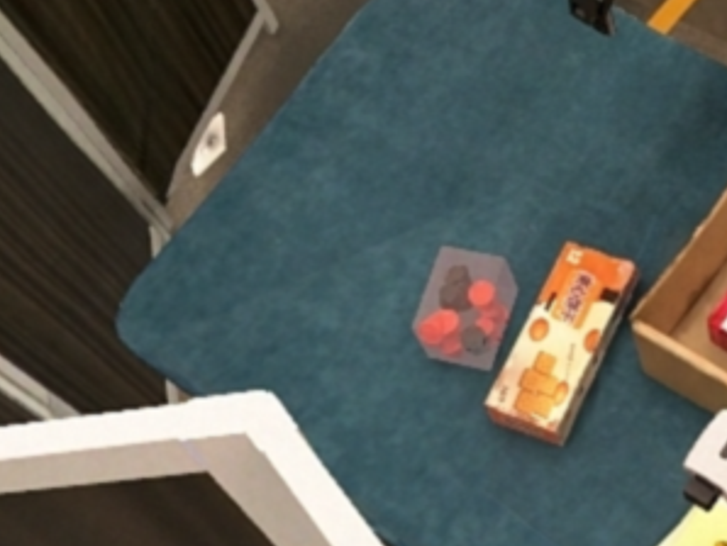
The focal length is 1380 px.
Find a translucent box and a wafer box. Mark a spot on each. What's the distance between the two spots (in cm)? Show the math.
Translucent box: at (467, 305), depth ≈ 156.0 cm
Wafer box: at (525, 396), depth ≈ 153.7 cm
Gap across the image ≈ 12.1 cm
Depth gap = 156.0 - 153.7 = 2.3 cm
Straight-line distance = sqrt(gap across the image^2 + depth gap^2) = sqrt(12.1^2 + 2.3^2) = 12.3 cm
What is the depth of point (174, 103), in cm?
261.9
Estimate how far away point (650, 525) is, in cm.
150.4
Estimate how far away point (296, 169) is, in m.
1.793
